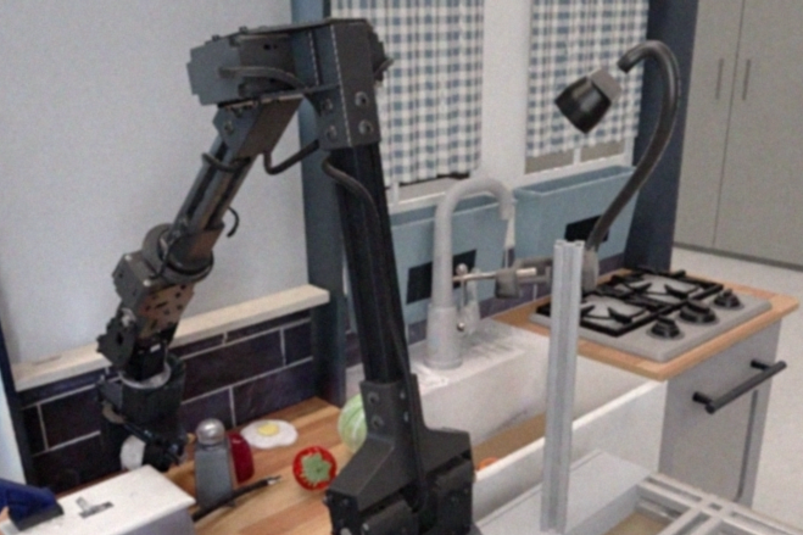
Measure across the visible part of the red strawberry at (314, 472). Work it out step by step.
Actual span ≈ 4.0 cm
Endpoints: (314, 446), (314, 491)
Apparent span = 491 - 446 = 45 px
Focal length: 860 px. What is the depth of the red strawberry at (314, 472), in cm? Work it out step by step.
Depth = focal length × actual span / apparent span = 860 × 4.0 / 45 = 76.4 cm
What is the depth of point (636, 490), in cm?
76.5
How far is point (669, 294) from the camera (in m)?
1.215
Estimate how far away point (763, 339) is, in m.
1.208
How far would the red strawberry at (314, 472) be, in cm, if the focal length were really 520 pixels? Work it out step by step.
Depth = focal length × actual span / apparent span = 520 × 4.0 / 45 = 46.2 cm
